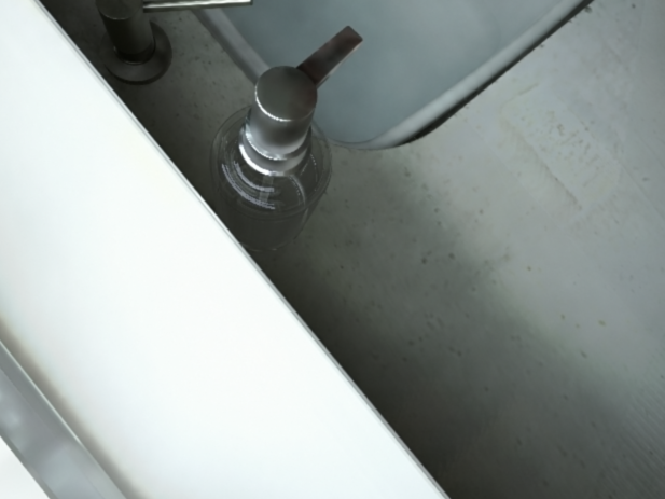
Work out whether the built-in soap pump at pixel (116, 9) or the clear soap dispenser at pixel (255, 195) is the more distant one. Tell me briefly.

The more distant is the built-in soap pump.

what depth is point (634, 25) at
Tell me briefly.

50.1 cm.

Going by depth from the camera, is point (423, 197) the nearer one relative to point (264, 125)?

no

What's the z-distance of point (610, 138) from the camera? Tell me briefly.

Roughly 47.9 cm.

